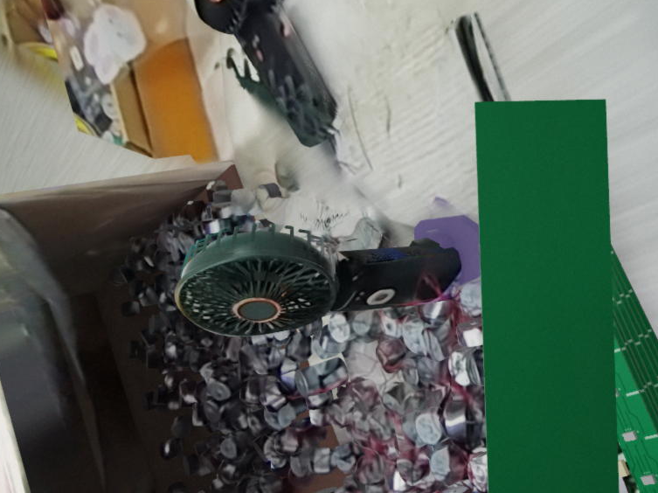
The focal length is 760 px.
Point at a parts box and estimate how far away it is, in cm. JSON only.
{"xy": [115, 71], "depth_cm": 71.3}
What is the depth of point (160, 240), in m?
0.820
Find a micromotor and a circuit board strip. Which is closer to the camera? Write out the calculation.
Micromotor: at (342, 452), depth ≈ 64.7 cm
Circuit board strip: at (565, 427), depth ≈ 17.7 cm
Comparison: 17.7 < 64.7
Closer to the camera: circuit board strip
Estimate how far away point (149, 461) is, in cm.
110.4
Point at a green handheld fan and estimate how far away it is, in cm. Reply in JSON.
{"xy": [275, 272], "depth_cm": 42.8}
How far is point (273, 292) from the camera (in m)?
0.406
